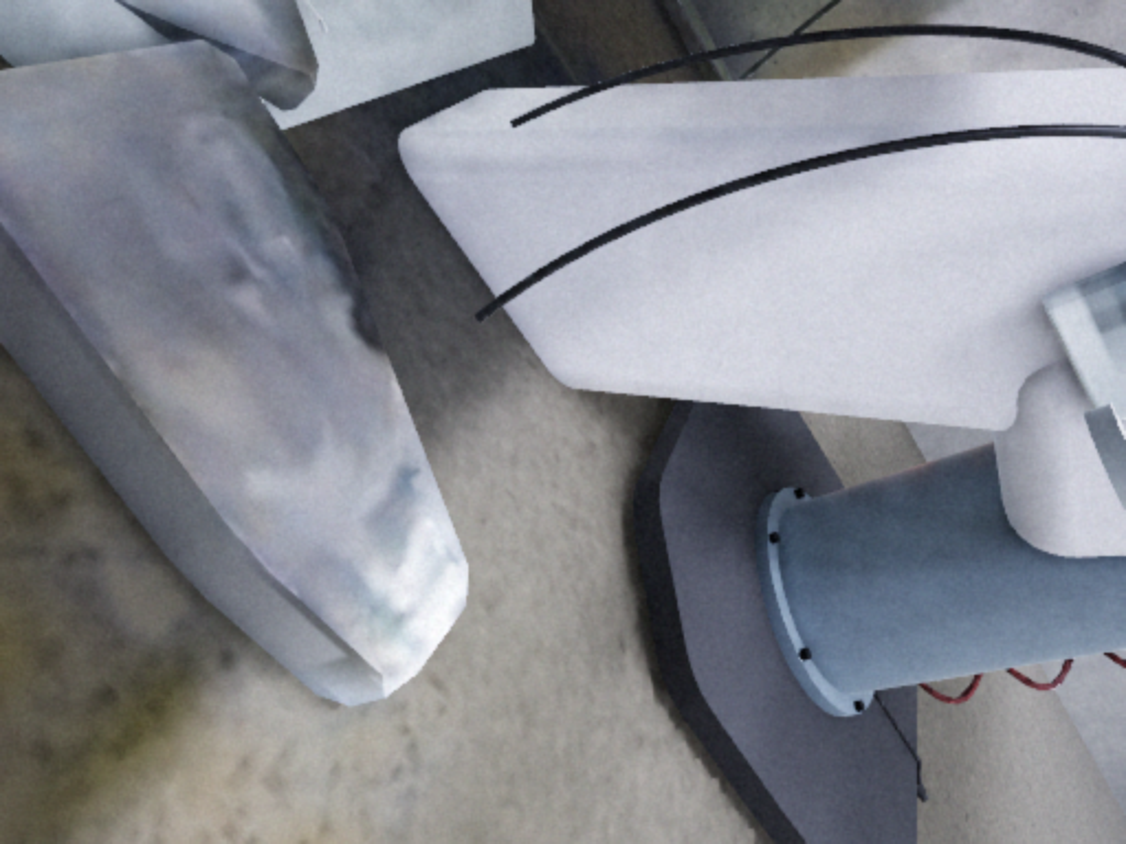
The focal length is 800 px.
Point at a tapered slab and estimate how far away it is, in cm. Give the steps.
Position in the image: (119, 212)
Edges: (82, 57), (329, 698)
Size in the image = √((329 - 82)² + (698 - 57)²) = 687 px
Actual size ≈ 29.6 cm
Distance from the camera = focal length · actual size / size in the image = 800 · 29.6 / 687 = 34.5 cm
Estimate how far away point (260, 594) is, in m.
0.334
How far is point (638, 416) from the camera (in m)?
0.698
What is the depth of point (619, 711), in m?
0.538
